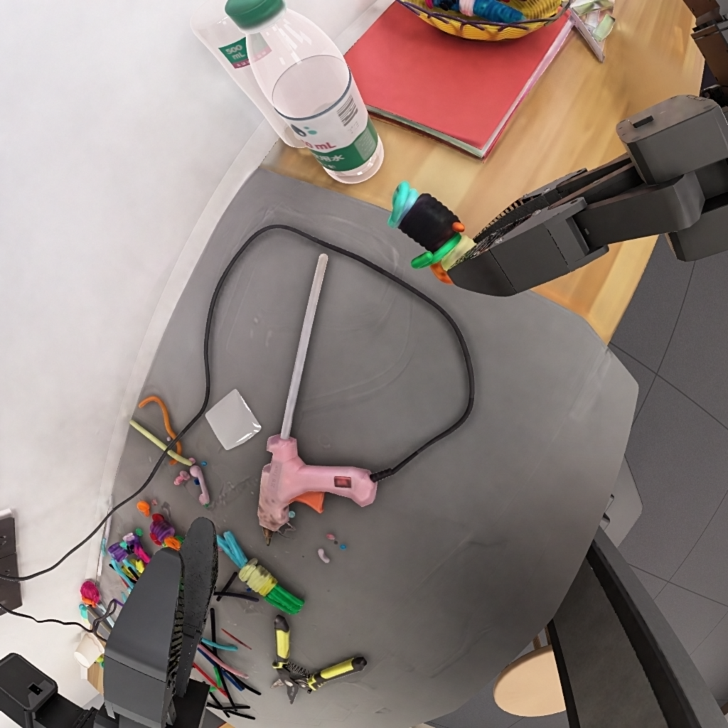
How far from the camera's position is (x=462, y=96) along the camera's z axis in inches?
11.47

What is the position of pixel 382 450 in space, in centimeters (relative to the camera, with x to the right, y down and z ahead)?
(1.6, 7.9, 32.0)

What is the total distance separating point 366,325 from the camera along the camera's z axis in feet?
1.047

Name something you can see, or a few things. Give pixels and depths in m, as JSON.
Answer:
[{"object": "clear water bottle", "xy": [318, 110], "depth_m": 0.209}, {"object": "pink hot glue gun", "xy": [275, 495], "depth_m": 0.321}, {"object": "white glue stick", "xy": [298, 370], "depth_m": 0.322}, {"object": "black doll", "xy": [411, 210], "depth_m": 0.198}, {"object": "glossy whitish square", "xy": [227, 425], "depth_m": 0.353}]

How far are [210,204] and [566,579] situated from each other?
560mm

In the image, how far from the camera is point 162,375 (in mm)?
395

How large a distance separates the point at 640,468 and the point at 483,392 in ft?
3.450

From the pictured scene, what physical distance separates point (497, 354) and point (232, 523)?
13.27 inches

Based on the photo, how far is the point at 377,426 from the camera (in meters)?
0.320

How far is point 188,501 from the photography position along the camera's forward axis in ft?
1.260

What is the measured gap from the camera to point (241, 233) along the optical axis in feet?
1.171

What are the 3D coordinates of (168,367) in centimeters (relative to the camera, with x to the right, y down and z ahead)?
(-23.8, 0.4, 39.2)

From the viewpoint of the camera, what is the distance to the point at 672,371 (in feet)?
2.826

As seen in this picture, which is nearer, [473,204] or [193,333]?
[473,204]

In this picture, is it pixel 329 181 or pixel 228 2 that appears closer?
pixel 228 2

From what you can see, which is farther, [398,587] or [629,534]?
[629,534]

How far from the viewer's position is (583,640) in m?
0.320

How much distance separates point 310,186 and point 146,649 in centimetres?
38.4
